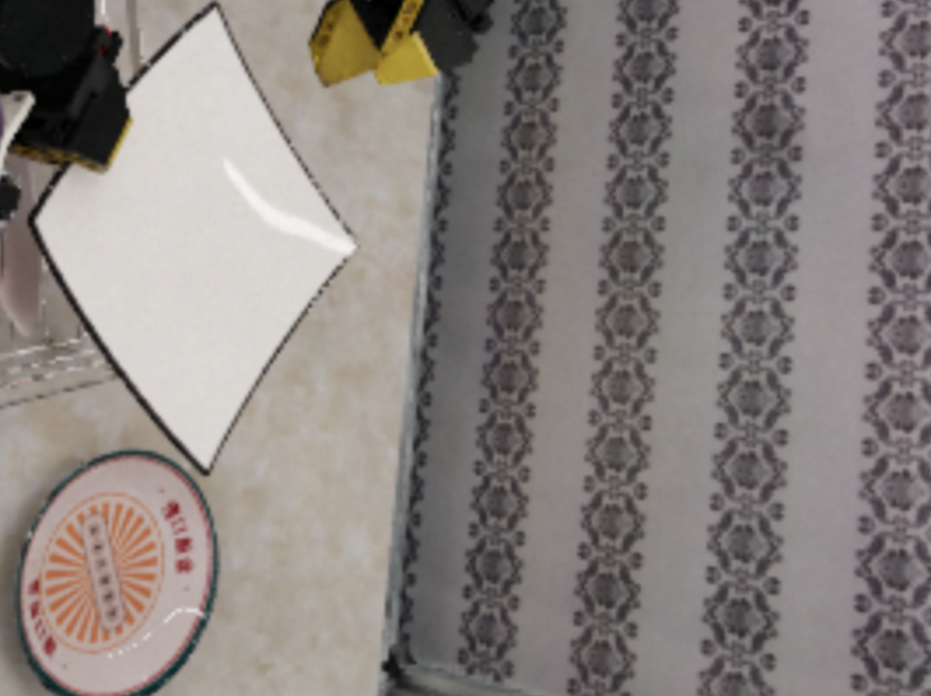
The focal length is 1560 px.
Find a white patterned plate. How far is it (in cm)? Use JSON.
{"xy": [96, 592], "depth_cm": 124.5}
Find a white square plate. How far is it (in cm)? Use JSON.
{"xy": [229, 271], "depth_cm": 101.2}
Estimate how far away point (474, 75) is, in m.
1.624
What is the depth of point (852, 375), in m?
1.252
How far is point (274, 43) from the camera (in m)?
1.425
